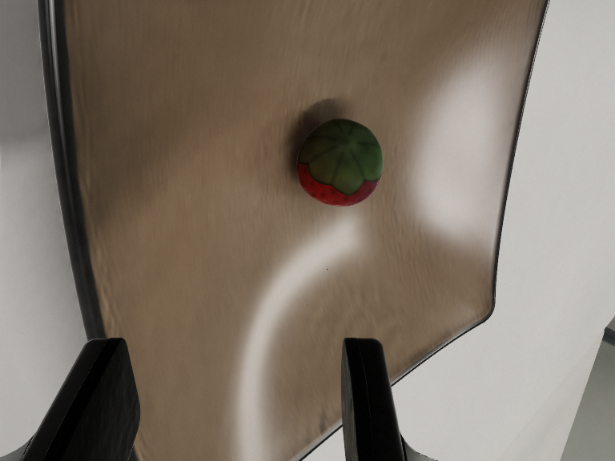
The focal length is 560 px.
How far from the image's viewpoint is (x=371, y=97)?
0.229m

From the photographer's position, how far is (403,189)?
26.0cm

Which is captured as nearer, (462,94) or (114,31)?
(114,31)

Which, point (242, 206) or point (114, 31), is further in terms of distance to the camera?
point (242, 206)

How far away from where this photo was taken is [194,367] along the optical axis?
187 mm

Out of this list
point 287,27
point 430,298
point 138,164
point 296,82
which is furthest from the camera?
point 430,298

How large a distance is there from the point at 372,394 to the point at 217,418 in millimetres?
123

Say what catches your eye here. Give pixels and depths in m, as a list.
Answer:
- strawberry [330, 162]: 0.195 m

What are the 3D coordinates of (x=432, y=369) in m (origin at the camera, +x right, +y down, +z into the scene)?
(0.101, 0.112, 0.450)

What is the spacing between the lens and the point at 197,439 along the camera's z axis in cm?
18.9

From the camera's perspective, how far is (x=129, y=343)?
0.149 meters

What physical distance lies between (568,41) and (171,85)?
36.1cm

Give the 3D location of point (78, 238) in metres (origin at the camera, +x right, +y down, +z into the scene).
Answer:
(-0.050, 0.002, 0.121)

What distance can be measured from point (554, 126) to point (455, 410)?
271 millimetres

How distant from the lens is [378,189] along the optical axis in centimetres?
25.4

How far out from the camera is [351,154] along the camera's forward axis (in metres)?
0.196

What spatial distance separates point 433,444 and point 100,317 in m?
0.455

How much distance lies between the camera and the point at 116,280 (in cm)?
13.9
